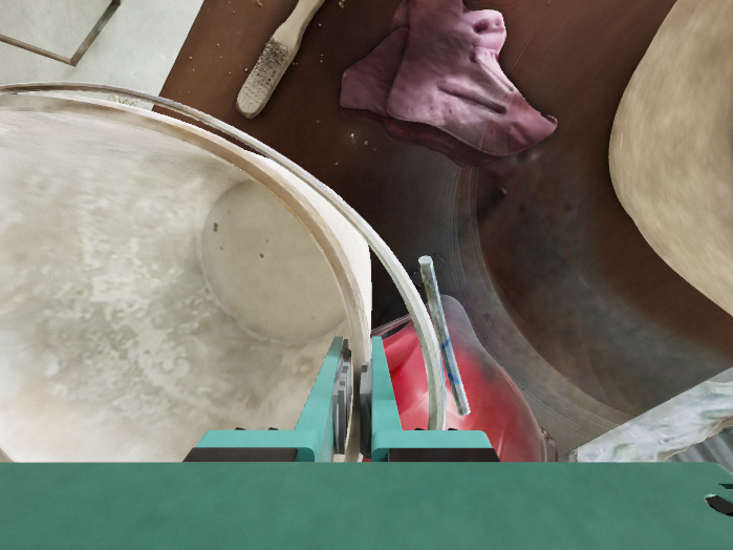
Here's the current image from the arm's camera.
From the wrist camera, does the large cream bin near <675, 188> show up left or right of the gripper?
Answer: Right!
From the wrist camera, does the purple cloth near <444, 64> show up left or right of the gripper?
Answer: Right!
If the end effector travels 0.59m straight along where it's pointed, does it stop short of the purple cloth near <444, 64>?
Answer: No
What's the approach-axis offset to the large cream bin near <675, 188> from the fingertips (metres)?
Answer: That'd be 0.055m.
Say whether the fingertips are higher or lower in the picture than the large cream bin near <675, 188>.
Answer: In the picture, the fingertips appear lower than the large cream bin near <675, 188>.
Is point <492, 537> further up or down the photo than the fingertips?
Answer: In the photo, point <492, 537> appears further down.
